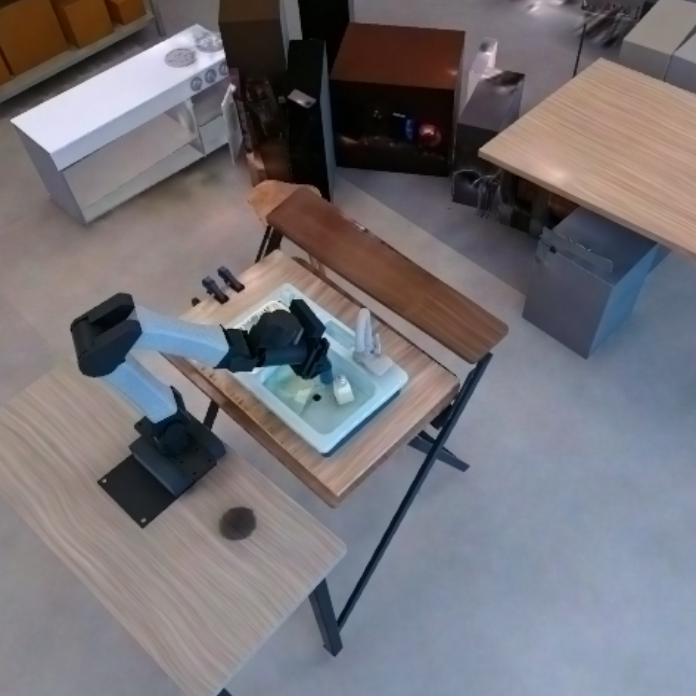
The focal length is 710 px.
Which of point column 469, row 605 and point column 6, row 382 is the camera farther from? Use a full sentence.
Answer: From the camera's viewpoint, the farther of point column 469, row 605 and point column 6, row 382 is point column 6, row 382.
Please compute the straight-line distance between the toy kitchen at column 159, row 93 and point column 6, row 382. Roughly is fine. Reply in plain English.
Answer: Straight-line distance, the toy kitchen at column 159, row 93 to point column 6, row 382: 1.3 m.
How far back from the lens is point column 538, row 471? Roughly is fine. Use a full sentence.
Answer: The estimated depth of point column 538, row 471 from the camera is 2.2 m.
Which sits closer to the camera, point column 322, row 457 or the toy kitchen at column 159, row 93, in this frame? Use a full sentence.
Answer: Measured from the camera, the closer of point column 322, row 457 and the toy kitchen at column 159, row 93 is point column 322, row 457.
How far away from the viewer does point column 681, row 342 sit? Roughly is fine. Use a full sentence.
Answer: The camera sees point column 681, row 342 at a depth of 2.5 m.
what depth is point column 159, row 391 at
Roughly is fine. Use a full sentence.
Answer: Relative to the camera, point column 159, row 391 sits at a depth of 1.4 m.
